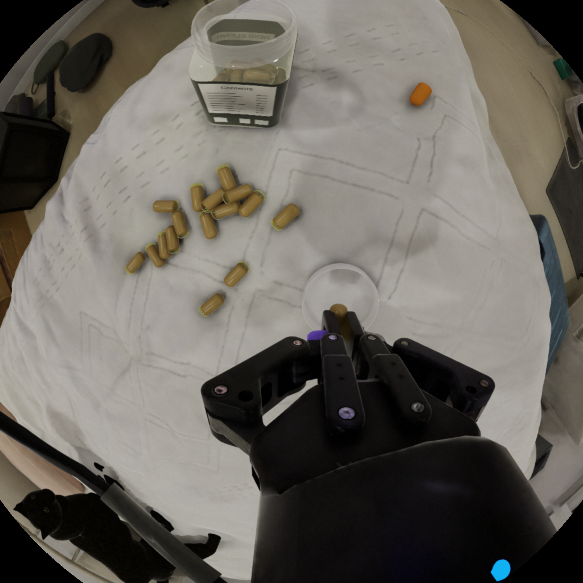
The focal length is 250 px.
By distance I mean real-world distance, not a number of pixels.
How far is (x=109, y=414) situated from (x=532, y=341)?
26.08 inches

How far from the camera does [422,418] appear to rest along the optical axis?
2.51 inches

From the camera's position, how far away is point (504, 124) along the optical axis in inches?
26.17

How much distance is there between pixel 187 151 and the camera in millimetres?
199

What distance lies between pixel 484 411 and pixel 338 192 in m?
0.379

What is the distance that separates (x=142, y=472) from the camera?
1.060 ft

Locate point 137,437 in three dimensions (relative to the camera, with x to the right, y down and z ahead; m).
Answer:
(-0.246, 0.233, 0.292)

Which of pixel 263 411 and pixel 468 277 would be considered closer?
pixel 263 411

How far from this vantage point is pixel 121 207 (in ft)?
0.662

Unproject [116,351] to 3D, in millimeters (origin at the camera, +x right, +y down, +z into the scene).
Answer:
(-228, 78, 260)

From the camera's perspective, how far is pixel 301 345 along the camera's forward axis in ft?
0.387

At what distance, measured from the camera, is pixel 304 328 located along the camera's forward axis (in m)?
0.232

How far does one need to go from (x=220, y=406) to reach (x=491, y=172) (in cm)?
38.3

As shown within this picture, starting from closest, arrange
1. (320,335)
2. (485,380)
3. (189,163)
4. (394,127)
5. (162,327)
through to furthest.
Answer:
(485,380) → (320,335) → (394,127) → (189,163) → (162,327)

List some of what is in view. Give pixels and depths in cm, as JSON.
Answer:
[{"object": "capsule", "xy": [258, 199], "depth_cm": 20.3}, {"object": "clear jar", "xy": [224, 81], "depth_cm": 11.5}]

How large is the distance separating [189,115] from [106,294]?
0.210m

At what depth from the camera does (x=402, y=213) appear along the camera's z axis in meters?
0.190

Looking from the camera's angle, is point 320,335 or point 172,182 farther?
point 172,182
